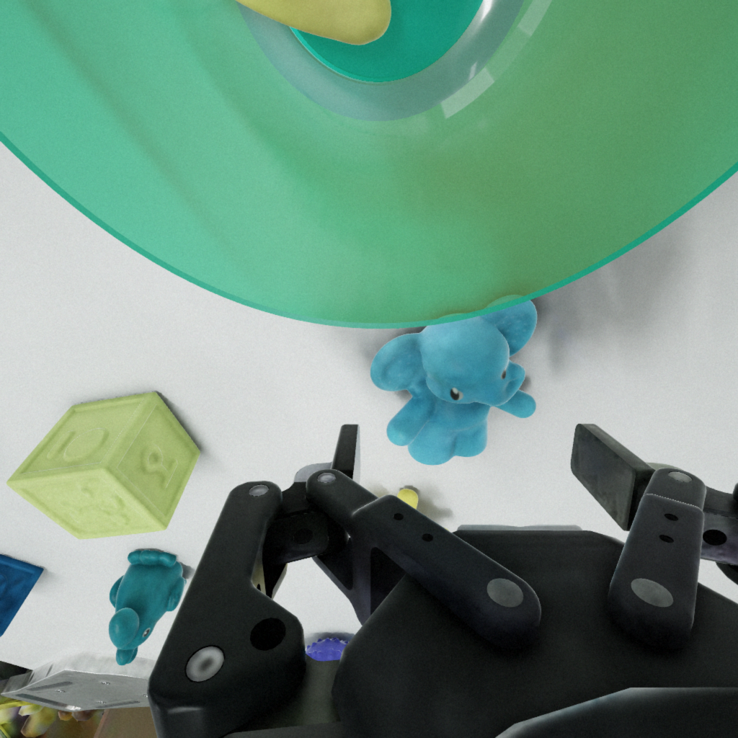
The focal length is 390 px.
Q: Does pixel <317, 508> appear deeper in the image than the lime green cube seen at <64, 478>?
A: no
Q: please estimate depth for the teal toy animal seen at <162, 579>
Answer in m. Leave out the unit.
A: 0.330
Q: Relative to the camera, is pixel <272, 474> farther off than the blue toy seen at <437, 362>?
A: yes
Q: Is it pixel <318, 396> or pixel <413, 544> that's closer to the camera?
A: pixel <413, 544>
Q: I'm wondering how far the teal toy animal seen at <162, 579> is from the lime green cube seen at <64, 478>. Answer in m. Leave out the unit.
A: 0.195
Q: Can you tell if pixel <364, 686> is closer to the camera than pixel <726, 477>?
A: yes
